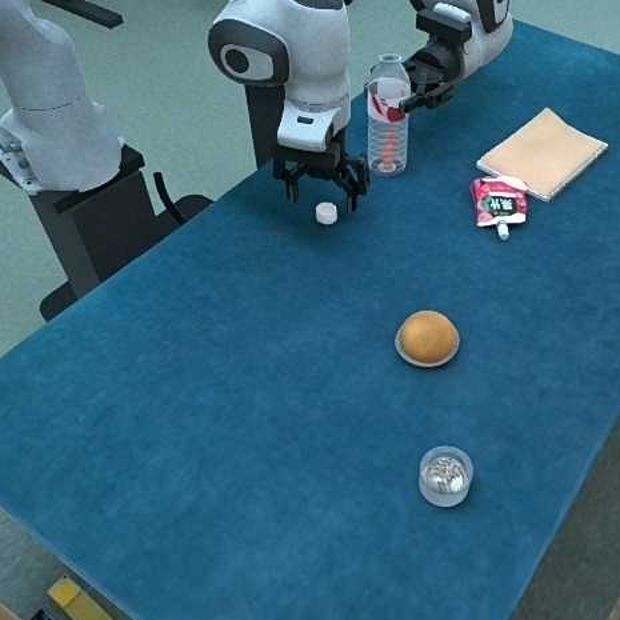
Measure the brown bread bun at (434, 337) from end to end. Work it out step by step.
True size: about 7.4 cm
Opposite edges: (400, 337), (455, 337)
Apparent size = 455 - 400 = 55 px
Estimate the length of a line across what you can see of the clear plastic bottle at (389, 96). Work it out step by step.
True size: about 21.6 cm
Opposite edges: (389, 41), (389, 175)
Apparent size = 175 - 41 = 134 px
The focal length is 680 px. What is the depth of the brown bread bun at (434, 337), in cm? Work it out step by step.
Depth = focal length * true size / apparent size = 680 * 7.4 / 55 = 91.5 cm
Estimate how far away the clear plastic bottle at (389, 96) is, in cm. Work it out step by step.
Depth = focal length * true size / apparent size = 680 * 21.6 / 134 = 109.6 cm
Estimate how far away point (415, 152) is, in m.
1.227
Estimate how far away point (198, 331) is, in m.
0.939
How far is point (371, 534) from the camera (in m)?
0.760
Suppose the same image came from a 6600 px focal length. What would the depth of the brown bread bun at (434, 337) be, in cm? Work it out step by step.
Depth = focal length * true size / apparent size = 6600 * 7.4 / 55 = 888.0 cm
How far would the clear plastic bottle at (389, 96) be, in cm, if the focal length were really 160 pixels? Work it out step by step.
Depth = focal length * true size / apparent size = 160 * 21.6 / 134 = 25.8 cm
